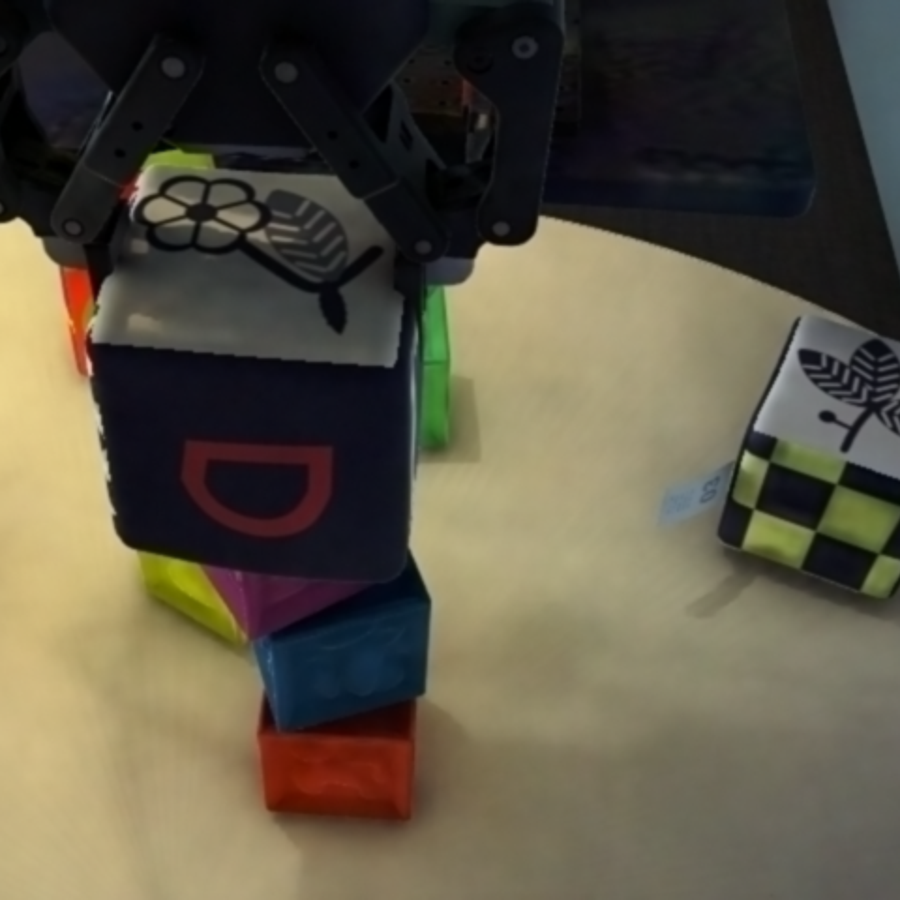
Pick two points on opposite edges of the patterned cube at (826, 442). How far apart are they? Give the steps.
True size: about 10.2 cm
Opposite edges: (786, 566), (864, 331)
Size in pixels = sqrt((864 - 786)^2 + (566 - 331)^2) = 248 px
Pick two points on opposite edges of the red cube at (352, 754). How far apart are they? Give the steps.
True size: about 5.5 cm
Opposite edges: (258, 748), (414, 759)
Size in pixels = sqrt((414 - 258)^2 + (759 - 748)^2) = 156 px
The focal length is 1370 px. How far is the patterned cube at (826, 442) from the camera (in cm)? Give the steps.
Distance from the camera = focal length * true size / size in pixels = 1370 * 10.2 / 248 = 56.3 cm
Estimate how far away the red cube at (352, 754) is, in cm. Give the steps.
Distance from the camera = focal length * true size / size in pixels = 1370 * 5.5 / 156 = 48.3 cm
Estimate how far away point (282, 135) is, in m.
0.313
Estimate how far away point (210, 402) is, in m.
0.335
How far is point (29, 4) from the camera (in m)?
0.303
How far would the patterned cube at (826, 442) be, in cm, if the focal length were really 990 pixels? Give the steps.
Distance from the camera = focal length * true size / size in pixels = 990 * 10.2 / 248 = 40.7 cm
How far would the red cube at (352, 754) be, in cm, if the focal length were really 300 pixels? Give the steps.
Distance from the camera = focal length * true size / size in pixels = 300 * 5.5 / 156 = 10.6 cm
